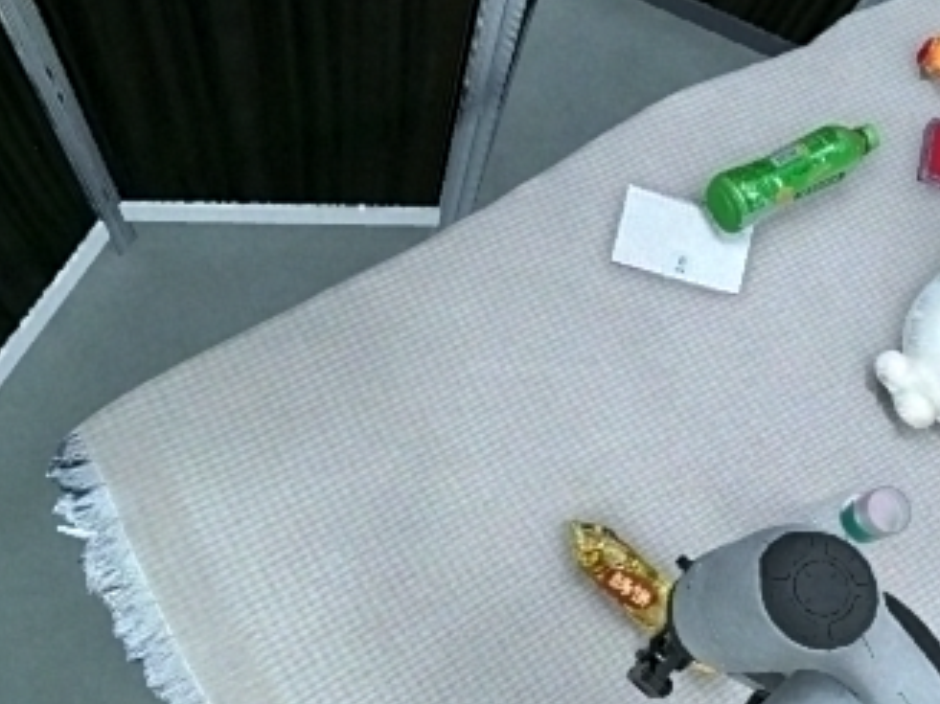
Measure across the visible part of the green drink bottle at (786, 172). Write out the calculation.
Physical size: about 6.1 cm
Edges: (776, 150), (800, 200)
Apparent size = sqrt((800 - 776)^2 + (200 - 150)^2) = 55 px
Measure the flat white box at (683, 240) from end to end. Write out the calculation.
Physical size: about 14.6 cm
Edges: (618, 223), (746, 257)
Apparent size = sqrt((746 - 618)^2 + (257 - 223)^2) = 132 px
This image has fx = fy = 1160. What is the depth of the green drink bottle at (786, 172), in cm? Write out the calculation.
Depth = focal length * physical size / apparent size = 1160 * 6.1 / 55 = 128.7 cm
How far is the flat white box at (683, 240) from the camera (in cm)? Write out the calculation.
Depth = focal length * physical size / apparent size = 1160 * 14.6 / 132 = 128.3 cm
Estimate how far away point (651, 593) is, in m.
1.115
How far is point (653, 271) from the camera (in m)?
1.247
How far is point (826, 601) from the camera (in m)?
0.669
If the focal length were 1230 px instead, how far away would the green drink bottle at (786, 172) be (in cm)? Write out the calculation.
Depth = focal length * physical size / apparent size = 1230 * 6.1 / 55 = 136.4 cm
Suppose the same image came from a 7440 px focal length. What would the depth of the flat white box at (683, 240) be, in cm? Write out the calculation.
Depth = focal length * physical size / apparent size = 7440 * 14.6 / 132 = 822.9 cm
